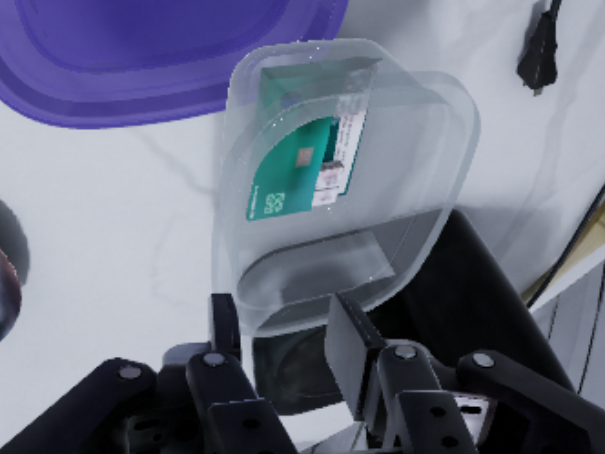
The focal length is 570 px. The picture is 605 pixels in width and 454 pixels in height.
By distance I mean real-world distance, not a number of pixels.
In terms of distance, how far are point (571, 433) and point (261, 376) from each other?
269 mm

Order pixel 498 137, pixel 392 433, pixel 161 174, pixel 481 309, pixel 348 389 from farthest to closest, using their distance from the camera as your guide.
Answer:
pixel 498 137
pixel 481 309
pixel 161 174
pixel 348 389
pixel 392 433

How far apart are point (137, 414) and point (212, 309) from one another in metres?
0.047

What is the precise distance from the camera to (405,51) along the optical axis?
0.278m

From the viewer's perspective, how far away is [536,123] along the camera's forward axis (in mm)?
349

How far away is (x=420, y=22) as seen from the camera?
0.268 meters

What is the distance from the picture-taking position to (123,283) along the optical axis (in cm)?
32.6

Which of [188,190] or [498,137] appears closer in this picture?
[188,190]

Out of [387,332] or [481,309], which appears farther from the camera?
[387,332]

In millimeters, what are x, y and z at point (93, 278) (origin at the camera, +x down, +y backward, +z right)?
(30, -315, -121)

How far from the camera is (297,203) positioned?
0.300 metres

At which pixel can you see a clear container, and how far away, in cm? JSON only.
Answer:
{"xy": [277, 294], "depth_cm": 30.1}

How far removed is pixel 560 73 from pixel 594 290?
276mm

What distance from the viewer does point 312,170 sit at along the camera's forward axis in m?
0.282

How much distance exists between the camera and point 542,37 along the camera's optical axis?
27.8 centimetres

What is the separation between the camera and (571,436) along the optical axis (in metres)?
0.104

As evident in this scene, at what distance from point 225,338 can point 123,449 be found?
37 mm

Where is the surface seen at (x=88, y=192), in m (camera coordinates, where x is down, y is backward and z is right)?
(-0.017, -0.272, -0.108)
